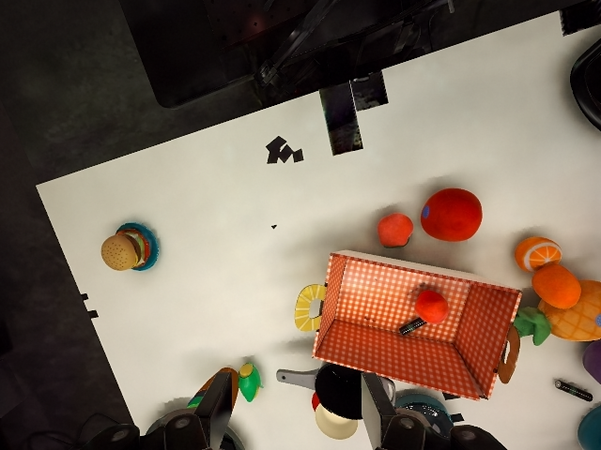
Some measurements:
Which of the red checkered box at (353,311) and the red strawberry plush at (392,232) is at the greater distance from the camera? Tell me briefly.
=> The red checkered box is more distant.
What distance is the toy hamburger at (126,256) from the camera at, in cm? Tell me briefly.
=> Estimated at 55.2 cm.
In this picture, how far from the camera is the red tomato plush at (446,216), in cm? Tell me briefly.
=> Looks like 43.1 cm.
